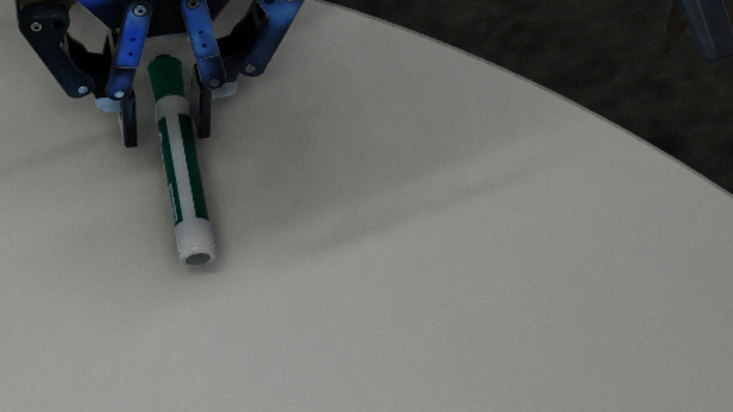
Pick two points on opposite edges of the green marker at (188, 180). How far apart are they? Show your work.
Real span ≈ 1.8 cm
Endpoints: (166, 184), (202, 178)
Span in pixels = √((202 − 166)² + (184 − 178)²) = 36 px
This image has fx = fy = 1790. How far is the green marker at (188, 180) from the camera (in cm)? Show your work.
Depth = focal length × real span / span in pixels = 1790 × 1.8 / 36 = 89.5 cm
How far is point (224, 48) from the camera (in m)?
0.874
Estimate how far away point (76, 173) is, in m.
0.909
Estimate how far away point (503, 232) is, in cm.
89.9
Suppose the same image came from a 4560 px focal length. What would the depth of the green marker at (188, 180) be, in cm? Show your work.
Depth = focal length × real span / span in pixels = 4560 × 1.8 / 36 = 228.0 cm
